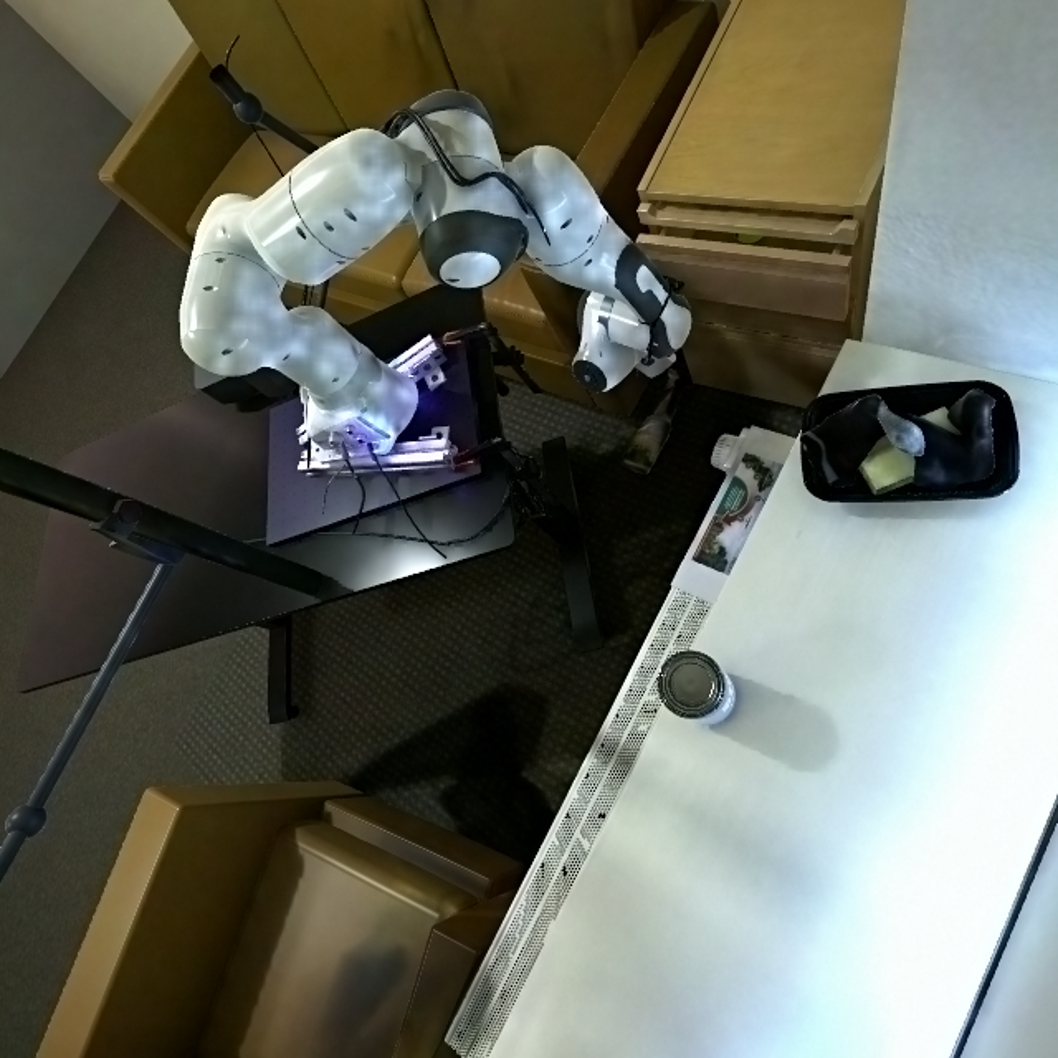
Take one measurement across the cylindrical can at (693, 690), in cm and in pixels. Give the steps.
Actual span ≈ 7.1 cm
Edge pixels: (672, 712), (718, 666)
Span in the image = √((718 - 672)² + (712 - 666)²) = 65 px
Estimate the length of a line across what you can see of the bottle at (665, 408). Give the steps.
Actual span ≈ 31.6 cm
Edge pixels: (632, 471), (684, 373)
Span in the image = √((684 - 632)² + (471 - 373)²) = 111 px
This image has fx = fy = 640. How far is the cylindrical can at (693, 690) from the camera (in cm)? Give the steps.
Distance = focal length · actual span / span in the image = 640 · 7.1 / 65 = 69.9 cm
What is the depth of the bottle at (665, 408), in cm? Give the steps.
Distance = focal length · actual span / span in the image = 640 · 31.6 / 111 = 182.2 cm
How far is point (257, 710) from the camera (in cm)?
204.9
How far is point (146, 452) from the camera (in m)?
1.481
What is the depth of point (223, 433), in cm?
139.2
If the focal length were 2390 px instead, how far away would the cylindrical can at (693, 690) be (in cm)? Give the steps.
Distance = focal length · actual span / span in the image = 2390 · 7.1 / 65 = 261.1 cm
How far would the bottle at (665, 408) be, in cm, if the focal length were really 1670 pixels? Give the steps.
Distance = focal length · actual span / span in the image = 1670 · 31.6 / 111 = 475.4 cm
